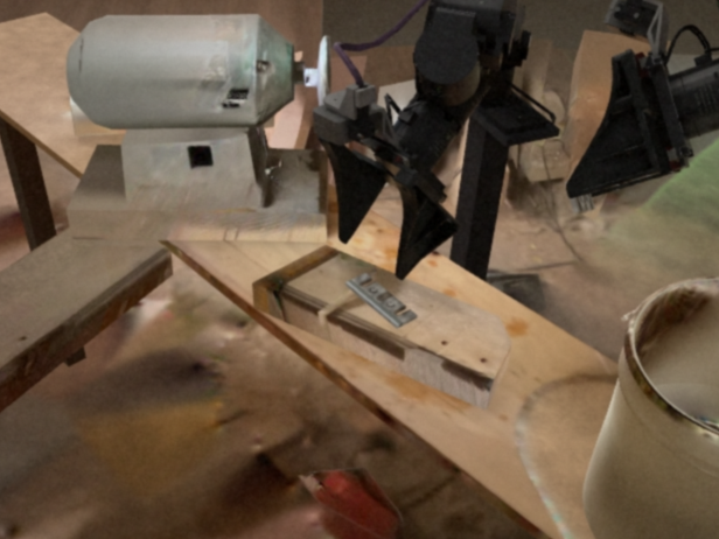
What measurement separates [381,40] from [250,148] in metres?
0.23

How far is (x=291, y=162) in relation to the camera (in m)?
1.06

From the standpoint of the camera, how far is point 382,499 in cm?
151.1

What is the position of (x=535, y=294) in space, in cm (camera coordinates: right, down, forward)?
(42.7, 6.1, 198.0)

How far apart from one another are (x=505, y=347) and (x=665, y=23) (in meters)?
0.33

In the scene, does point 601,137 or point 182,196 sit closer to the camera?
point 601,137

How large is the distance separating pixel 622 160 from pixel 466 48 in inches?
6.58

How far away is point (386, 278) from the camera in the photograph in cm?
89.3

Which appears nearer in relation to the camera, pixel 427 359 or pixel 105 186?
pixel 427 359

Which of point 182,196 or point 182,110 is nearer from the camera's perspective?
point 182,110

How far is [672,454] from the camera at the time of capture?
56.5 cm

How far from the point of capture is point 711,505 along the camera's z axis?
22.17 inches

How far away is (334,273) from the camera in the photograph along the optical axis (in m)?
0.90

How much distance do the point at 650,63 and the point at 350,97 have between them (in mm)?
251

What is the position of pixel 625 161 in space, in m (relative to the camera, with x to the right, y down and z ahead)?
(0.219, -0.089, 0.670)

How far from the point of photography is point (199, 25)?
2.896 feet

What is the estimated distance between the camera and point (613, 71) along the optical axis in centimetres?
65.2

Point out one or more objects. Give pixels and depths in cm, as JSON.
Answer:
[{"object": "pale wooden board", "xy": [452, 342], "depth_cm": 81.9}, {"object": "grey slotted metal blade", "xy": [383, 299], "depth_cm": 85.8}]
